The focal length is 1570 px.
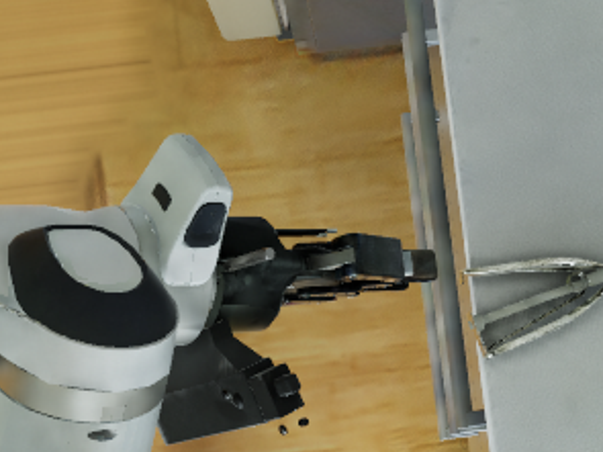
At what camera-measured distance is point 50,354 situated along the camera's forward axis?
0.836 m

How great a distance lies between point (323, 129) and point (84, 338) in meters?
1.172

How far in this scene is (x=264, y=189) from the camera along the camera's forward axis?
1.974m

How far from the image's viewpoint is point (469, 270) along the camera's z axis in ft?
3.357

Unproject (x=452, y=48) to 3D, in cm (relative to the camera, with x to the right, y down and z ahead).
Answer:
(10.2, -12.1, 106.2)

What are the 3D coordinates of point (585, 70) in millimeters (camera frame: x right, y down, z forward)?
(192, -106, 1054)

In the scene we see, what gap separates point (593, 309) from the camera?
1028 millimetres

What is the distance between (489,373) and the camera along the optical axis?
3.369ft

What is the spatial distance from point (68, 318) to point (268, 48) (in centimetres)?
120.2

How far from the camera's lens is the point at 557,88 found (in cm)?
105.3

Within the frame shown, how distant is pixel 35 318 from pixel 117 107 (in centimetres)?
118.5

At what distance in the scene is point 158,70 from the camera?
2006mm

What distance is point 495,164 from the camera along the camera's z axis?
1.048 metres

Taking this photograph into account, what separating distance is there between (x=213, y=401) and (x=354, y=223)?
1.006 m
